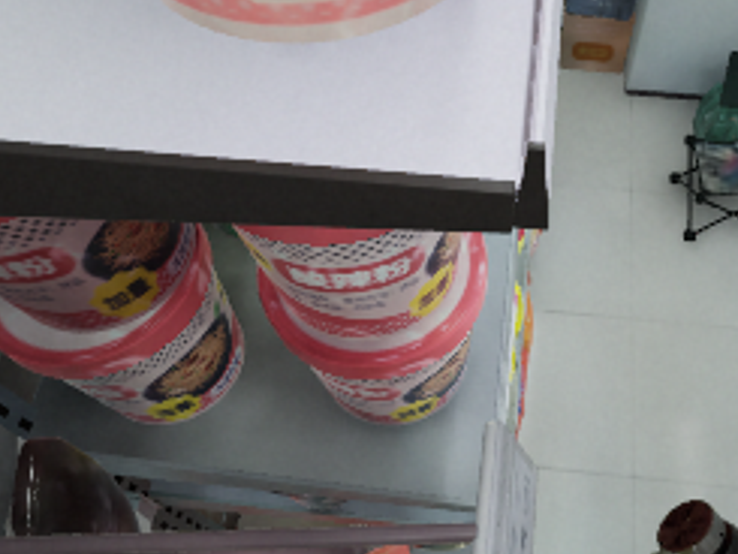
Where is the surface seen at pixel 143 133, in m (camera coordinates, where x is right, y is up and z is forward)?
(-0.050, 0.032, 0.175)

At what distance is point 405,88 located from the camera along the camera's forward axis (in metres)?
0.17

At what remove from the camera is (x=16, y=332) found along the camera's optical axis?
36.2 centimetres

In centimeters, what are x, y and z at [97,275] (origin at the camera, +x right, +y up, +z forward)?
(-10.9, -0.1, 31.7)

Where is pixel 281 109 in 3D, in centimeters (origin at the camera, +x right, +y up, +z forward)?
(-1.8, 3.9, 17.4)

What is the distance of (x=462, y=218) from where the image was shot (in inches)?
6.45

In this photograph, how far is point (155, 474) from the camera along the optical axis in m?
0.45

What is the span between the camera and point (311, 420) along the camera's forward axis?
17.14 inches

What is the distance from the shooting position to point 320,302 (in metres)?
0.30

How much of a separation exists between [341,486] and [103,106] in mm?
285

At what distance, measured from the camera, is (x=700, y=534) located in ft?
1.94

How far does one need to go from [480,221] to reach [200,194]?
0.07 meters

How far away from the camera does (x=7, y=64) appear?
0.19m

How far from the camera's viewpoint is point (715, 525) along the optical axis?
59.2cm
